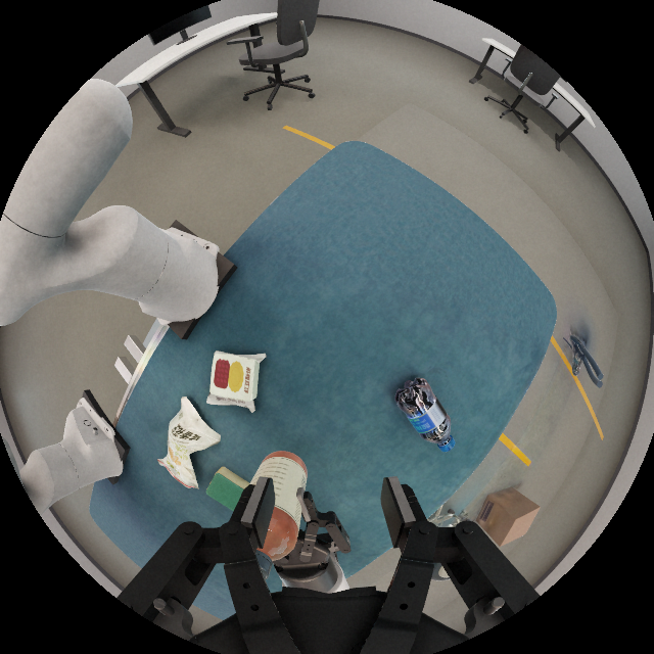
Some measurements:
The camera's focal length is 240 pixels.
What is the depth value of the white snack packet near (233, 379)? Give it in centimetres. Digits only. 36.2
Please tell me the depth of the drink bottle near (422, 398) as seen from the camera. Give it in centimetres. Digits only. 32.9
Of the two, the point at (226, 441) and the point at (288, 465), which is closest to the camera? point at (288, 465)
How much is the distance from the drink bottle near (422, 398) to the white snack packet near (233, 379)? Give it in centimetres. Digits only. 30.1
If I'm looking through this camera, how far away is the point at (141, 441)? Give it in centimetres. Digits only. 37.7
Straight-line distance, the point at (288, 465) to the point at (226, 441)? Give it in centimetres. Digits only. 20.1
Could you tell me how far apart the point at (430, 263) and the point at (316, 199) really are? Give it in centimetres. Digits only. 25.6
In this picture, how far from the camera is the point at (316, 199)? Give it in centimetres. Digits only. 42.5
